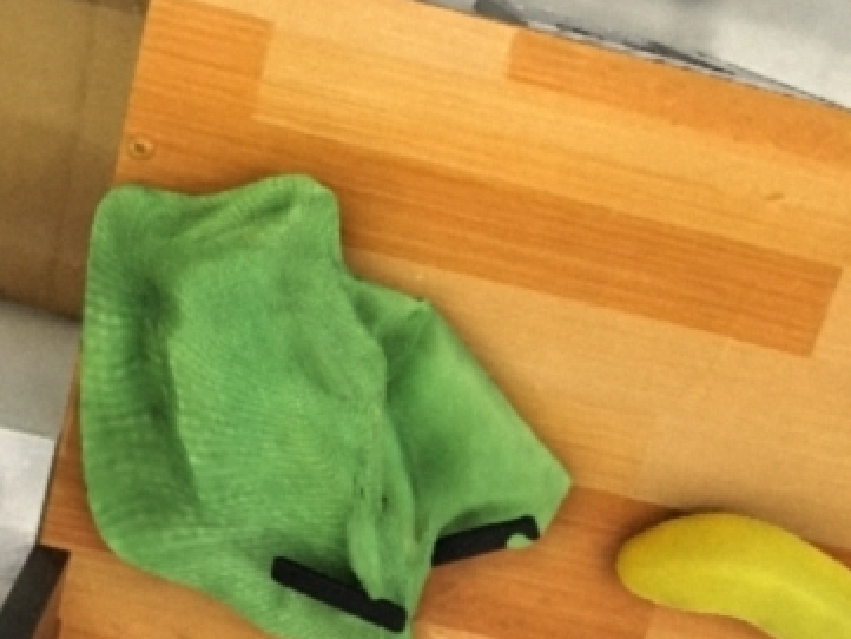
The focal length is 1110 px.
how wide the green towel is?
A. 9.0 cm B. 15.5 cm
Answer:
B
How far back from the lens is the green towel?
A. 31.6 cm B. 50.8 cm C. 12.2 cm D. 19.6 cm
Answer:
A
